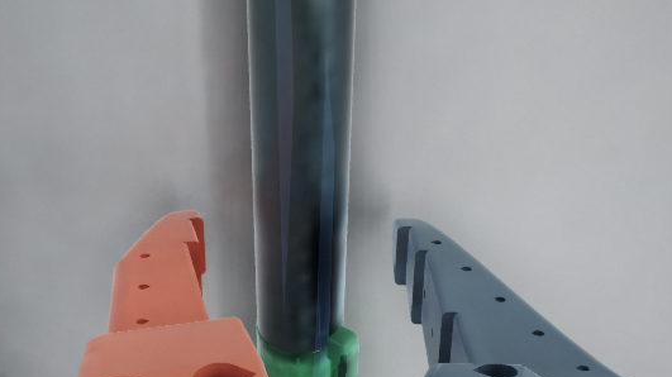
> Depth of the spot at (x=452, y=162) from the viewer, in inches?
6.7 in.
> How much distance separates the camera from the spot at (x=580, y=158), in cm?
17.1 cm.
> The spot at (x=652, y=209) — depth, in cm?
17.8 cm.
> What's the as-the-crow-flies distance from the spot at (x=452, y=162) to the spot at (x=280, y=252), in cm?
3.5 cm.
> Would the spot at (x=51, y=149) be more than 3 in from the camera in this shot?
Yes.
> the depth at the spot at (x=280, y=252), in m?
0.163 m.
